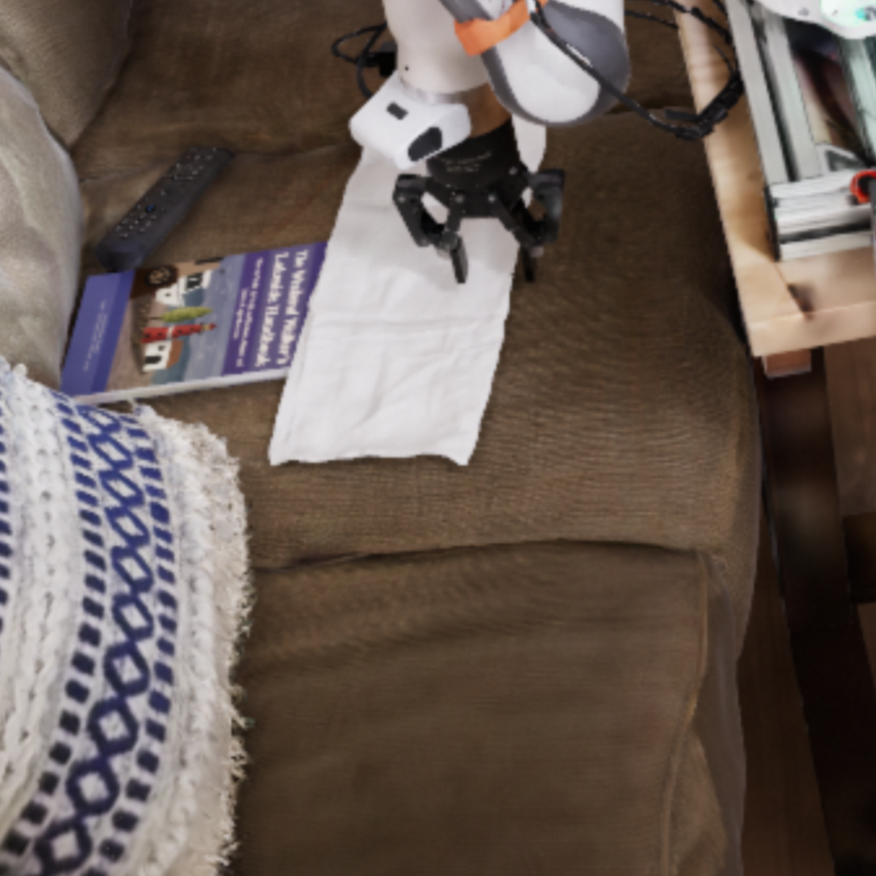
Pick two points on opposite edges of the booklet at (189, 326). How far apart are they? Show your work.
Actual span ≈ 21.5 cm
Opposite edges: (70, 344), (309, 309)
Span in pixels = sqrt((309 - 70)^2 + (344 - 309)^2) = 242 px
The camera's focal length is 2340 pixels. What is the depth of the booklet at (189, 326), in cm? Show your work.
Distance = focal length * actual span / span in pixels = 2340 * 21.5 / 242 = 207.9 cm
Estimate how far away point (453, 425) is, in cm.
184.7
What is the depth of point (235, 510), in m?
1.78
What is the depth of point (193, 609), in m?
1.66
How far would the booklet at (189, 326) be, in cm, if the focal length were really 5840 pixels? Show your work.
Distance = focal length * actual span / span in pixels = 5840 * 21.5 / 242 = 518.8 cm
